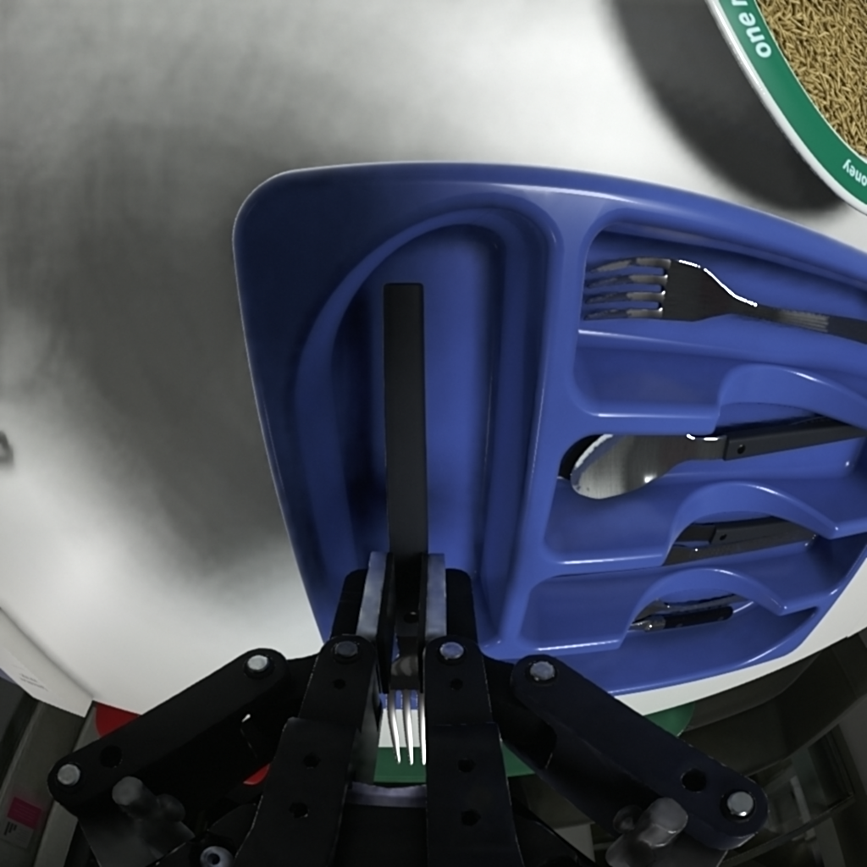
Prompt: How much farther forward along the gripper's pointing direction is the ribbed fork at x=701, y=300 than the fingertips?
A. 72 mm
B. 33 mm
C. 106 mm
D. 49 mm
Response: D.

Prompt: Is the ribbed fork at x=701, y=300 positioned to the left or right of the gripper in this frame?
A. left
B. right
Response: B.

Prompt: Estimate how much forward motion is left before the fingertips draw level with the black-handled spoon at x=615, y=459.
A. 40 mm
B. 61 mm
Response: B.

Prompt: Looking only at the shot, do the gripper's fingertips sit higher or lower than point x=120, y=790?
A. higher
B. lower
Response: A.

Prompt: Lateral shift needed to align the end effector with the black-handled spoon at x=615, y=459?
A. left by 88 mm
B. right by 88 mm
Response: B.

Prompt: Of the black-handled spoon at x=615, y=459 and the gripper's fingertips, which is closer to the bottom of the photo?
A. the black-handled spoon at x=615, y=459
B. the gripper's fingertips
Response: B.

